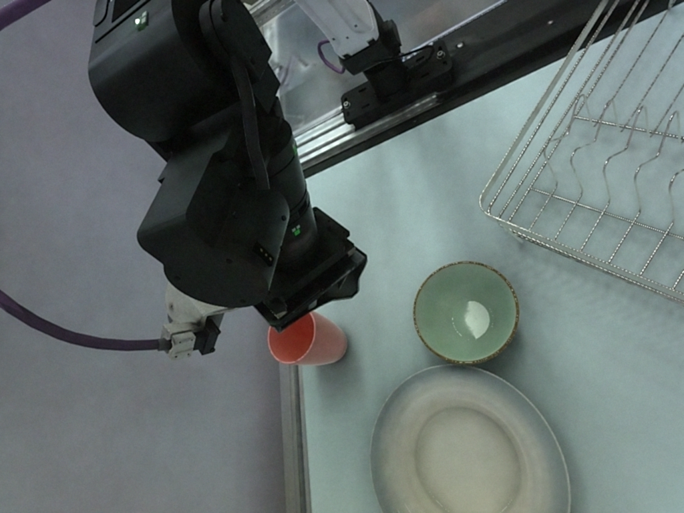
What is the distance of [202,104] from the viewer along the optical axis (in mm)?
200

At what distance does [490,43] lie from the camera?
2.053ft

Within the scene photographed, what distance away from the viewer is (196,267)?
0.645 feet

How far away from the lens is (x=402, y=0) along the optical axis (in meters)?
0.774

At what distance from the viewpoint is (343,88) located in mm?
772

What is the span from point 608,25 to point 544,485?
618 mm

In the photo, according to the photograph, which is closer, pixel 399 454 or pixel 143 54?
pixel 143 54

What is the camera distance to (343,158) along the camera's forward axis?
732 millimetres

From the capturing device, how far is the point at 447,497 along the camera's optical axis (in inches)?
17.45

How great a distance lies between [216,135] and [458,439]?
1.408 feet

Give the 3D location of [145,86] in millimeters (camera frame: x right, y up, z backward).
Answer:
(-98, 85, -191)

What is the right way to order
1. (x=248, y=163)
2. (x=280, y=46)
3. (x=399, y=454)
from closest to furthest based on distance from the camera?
(x=248, y=163)
(x=399, y=454)
(x=280, y=46)

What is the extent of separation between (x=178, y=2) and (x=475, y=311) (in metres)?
0.440

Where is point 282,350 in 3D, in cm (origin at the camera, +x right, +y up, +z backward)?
(-8.3, -13.0, -53.1)

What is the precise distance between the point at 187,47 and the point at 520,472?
0.485 metres

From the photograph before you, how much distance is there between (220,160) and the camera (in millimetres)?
200

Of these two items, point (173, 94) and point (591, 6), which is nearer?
point (173, 94)
